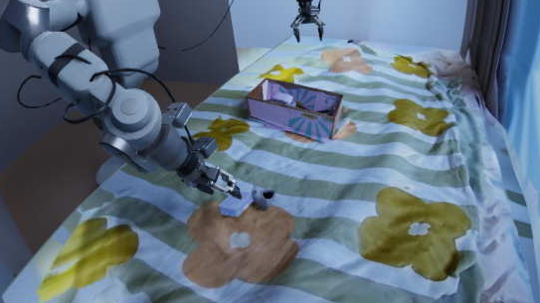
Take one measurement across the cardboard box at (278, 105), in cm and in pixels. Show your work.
True span: about 33.0 cm
Endpoints: (245, 97), (338, 119)
Span in the image = sqrt((338 - 245)^2 + (119 - 97)^2) = 96 px
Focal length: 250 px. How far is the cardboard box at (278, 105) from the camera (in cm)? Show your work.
Distance from the camera = focal length * true span / span in the image = 250 * 33.0 / 96 = 85.9 cm
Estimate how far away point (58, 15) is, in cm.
44.6
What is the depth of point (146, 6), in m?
0.765
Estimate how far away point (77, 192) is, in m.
1.575
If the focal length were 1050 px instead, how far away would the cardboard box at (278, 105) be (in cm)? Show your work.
Distance from the camera = focal length * true span / span in the image = 1050 * 33.0 / 96 = 360.9 cm
